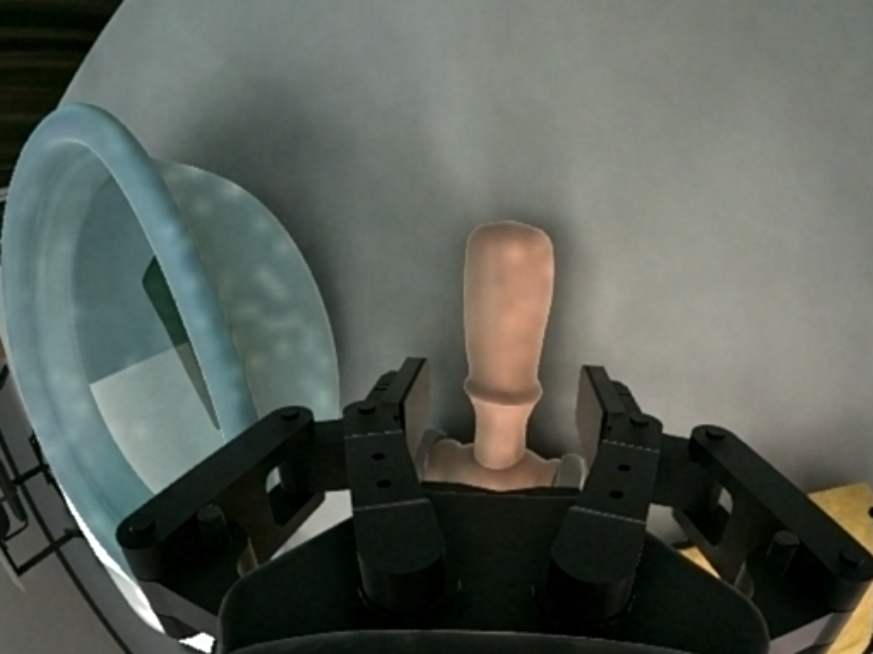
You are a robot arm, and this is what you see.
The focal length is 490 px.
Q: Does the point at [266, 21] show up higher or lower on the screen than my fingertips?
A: higher
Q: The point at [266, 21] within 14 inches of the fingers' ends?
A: yes
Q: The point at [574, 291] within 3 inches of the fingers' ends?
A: yes
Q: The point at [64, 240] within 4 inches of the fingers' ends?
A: no
